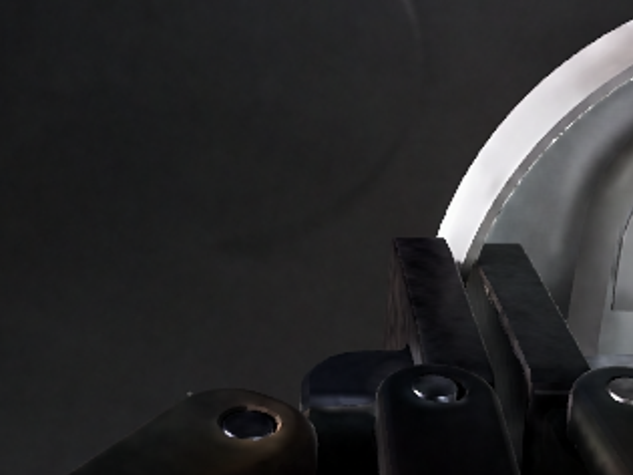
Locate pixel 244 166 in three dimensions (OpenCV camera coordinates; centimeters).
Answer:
(-1.8, -1.7, 32.9)

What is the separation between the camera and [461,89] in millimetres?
326

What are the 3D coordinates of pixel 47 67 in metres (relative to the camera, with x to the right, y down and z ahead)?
(-0.063, -0.040, 0.317)

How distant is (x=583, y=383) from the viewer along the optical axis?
129 millimetres

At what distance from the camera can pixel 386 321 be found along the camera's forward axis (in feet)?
0.563

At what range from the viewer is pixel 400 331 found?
0.157 metres

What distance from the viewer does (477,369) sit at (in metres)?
0.137

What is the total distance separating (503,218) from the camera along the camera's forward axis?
0.178 m

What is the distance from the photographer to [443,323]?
0.477 ft

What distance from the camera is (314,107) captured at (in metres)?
0.325

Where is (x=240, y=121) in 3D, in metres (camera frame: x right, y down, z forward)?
(-0.018, -0.028, 0.325)

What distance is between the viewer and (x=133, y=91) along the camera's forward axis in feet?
1.052
